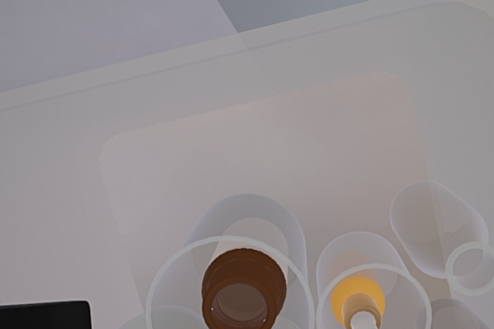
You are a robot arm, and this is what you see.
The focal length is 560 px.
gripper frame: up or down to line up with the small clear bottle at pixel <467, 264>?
down
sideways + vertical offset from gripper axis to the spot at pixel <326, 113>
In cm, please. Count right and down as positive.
(1.2, -2.2)
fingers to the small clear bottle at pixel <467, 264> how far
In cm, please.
19.9
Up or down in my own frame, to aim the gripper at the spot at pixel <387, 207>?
down
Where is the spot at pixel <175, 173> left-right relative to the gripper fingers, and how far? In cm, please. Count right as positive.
-7.5
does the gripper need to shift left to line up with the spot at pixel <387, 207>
no
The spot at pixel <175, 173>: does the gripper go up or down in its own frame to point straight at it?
down
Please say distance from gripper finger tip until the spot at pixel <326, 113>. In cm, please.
22.3
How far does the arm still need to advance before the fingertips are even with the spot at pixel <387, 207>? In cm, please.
22.1
